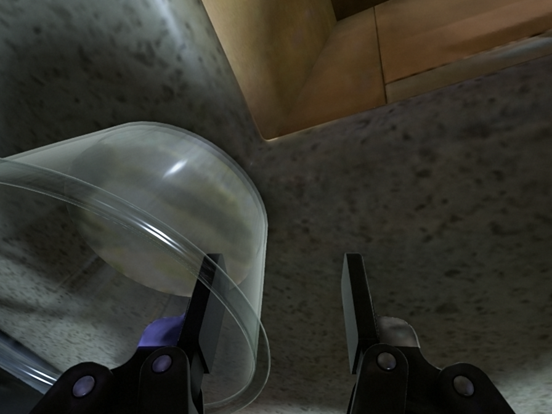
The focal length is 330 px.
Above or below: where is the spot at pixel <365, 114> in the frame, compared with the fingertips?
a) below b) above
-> b
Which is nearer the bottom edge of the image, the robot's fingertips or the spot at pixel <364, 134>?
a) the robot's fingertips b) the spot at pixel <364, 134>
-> a
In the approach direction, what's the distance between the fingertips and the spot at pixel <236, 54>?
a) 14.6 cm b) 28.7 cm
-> a
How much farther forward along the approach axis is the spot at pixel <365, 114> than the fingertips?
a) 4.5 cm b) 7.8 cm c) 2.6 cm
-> a
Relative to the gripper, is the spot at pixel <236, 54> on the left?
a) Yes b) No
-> a
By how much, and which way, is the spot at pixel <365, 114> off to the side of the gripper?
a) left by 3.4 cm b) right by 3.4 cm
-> b
